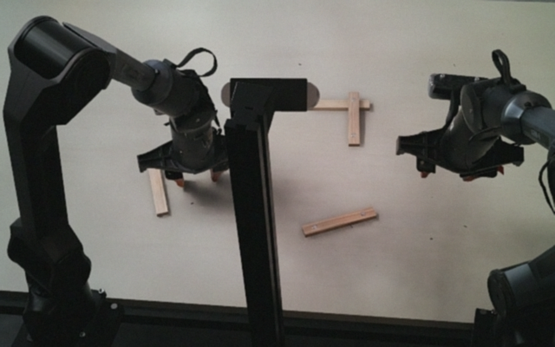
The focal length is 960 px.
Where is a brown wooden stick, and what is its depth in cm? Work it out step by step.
Location: (349, 218)
Edge pixels: (302, 232), (375, 212)
Apparent size = √((375 - 302)² + (232 - 212)²) = 76 px
True size ≈ 11.1 cm
Depth = focal length · true size / apparent size = 960 · 11.1 / 76 = 140.2 cm
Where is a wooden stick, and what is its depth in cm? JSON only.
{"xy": [352, 140], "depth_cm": 150.8}
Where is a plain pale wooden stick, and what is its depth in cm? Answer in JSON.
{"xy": [153, 177], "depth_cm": 147.8}
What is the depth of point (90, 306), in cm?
126.8
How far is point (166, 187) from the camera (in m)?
1.472
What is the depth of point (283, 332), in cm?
108.9
